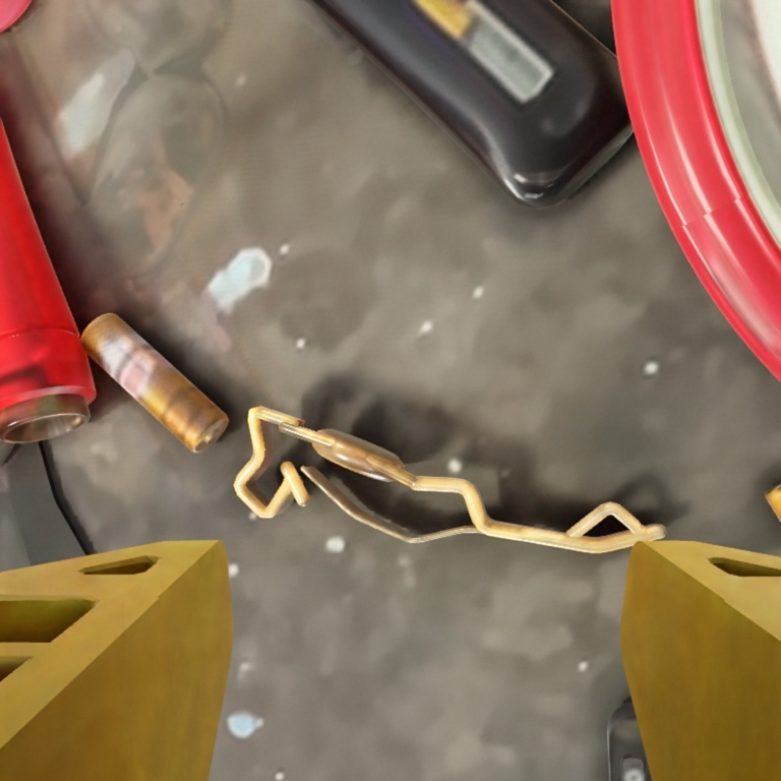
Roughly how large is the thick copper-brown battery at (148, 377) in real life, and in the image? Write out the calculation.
Real size ~ 5.0 cm
Edge pixels: (89, 324), (216, 439)
Apparent size = sqrt((216 - 89)**2 + (439 - 324)**2) = 171 px
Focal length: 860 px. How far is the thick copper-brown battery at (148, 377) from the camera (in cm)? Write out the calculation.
Depth = focal length * real size / apparent size = 860 * 5.0 / 171 = 25.1 cm
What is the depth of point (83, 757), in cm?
5.1
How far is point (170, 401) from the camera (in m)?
0.241
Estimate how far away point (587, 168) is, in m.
0.221
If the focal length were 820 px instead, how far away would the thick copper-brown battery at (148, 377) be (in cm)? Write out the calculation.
Depth = focal length * real size / apparent size = 820 * 5.0 / 171 = 24.0 cm
